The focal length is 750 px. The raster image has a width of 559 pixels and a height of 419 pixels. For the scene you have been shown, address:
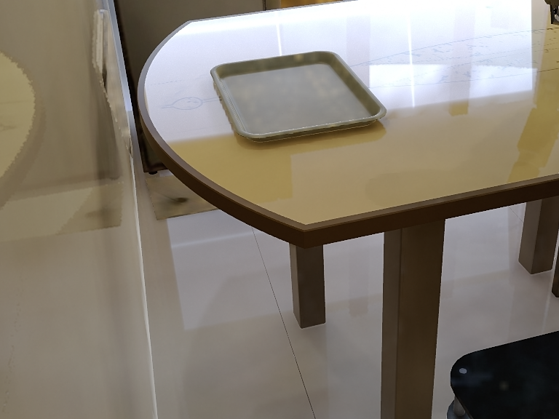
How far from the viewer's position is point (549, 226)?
1.95 m

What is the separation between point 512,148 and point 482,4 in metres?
0.66

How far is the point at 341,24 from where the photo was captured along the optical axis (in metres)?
1.52

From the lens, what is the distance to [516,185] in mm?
947

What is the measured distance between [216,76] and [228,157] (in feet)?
0.84

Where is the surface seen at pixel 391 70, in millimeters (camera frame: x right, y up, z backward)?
(196, 241, -1294)

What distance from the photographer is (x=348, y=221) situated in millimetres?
901

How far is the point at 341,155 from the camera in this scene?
104.4 cm

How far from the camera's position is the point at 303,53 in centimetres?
133.5

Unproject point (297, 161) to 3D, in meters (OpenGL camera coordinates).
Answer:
(0.025, 0.066, -1.035)

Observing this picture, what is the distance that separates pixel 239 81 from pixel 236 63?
0.04 metres

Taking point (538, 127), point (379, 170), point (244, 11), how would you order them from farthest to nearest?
point (244, 11), point (538, 127), point (379, 170)

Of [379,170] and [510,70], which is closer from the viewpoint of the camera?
[379,170]

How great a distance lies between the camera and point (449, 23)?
1487 mm

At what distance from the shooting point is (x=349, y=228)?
90.5 cm

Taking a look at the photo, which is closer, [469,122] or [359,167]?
[359,167]

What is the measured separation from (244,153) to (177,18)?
4.673 ft

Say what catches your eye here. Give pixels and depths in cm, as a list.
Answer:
- green tray [300, 78]: 128.0 cm
